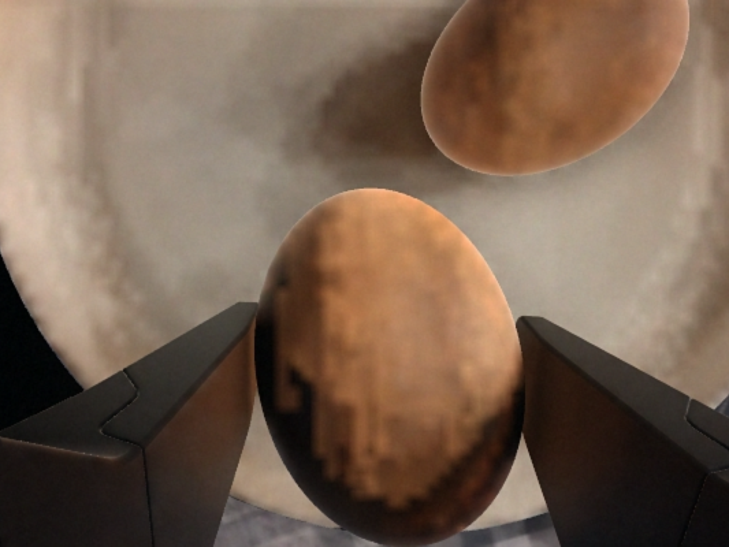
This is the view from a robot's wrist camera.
<question>From where this photo was taken, how far away is the brown egg at <367, 390>?</question>
<answer>8.4 cm.</answer>
<question>What's the camera depth reading for the surface at <67, 10>?</question>
<answer>15.0 cm.</answer>
<question>What is the Euclidean distance between the surface at <240, 259> and the brown egg at <367, 390>?</question>
<answer>9.0 cm.</answer>
